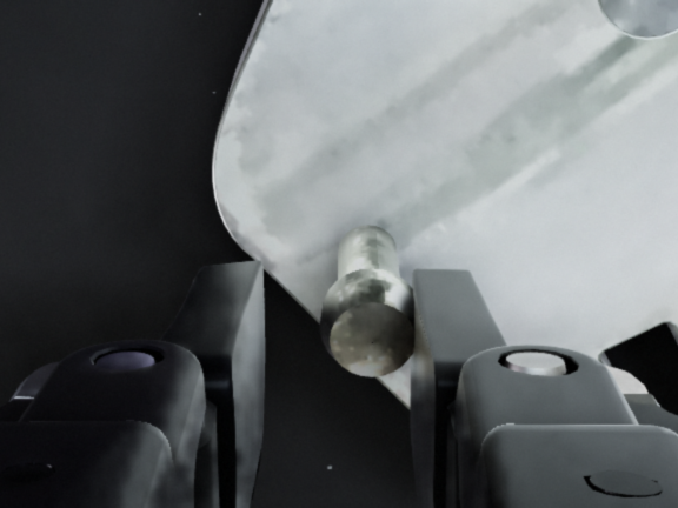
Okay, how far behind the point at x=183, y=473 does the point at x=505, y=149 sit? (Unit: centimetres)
6 cm
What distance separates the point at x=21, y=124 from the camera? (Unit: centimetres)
15 cm
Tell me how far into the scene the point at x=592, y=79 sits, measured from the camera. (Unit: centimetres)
13 cm
